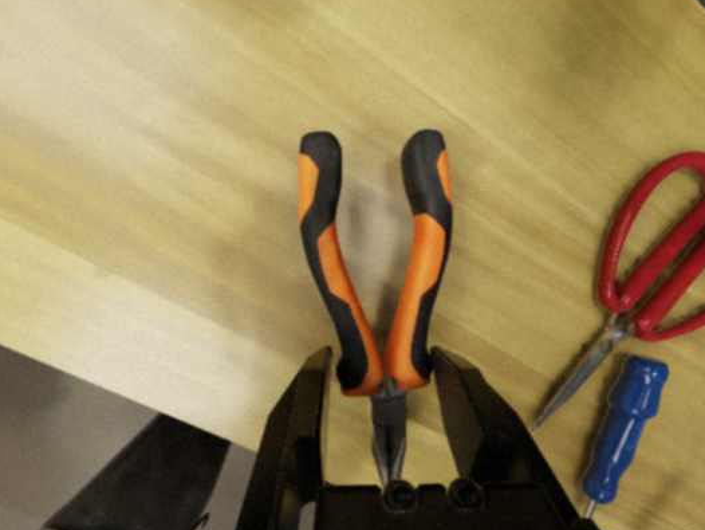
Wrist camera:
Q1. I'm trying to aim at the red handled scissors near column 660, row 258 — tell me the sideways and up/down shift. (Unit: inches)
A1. The gripper is lined up with the red handled scissors once it moves 5.7 inches right and 1.0 inches up.

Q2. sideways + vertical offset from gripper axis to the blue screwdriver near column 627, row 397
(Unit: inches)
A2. In the gripper's frame, pointing the fingers straight at the blue screwdriver near column 627, row 397 calls for a shift of 5.3 inches right and 1.7 inches down.

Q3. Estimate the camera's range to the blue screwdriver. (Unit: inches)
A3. The z-distance from the camera to the blue screwdriver is 6.5 inches.

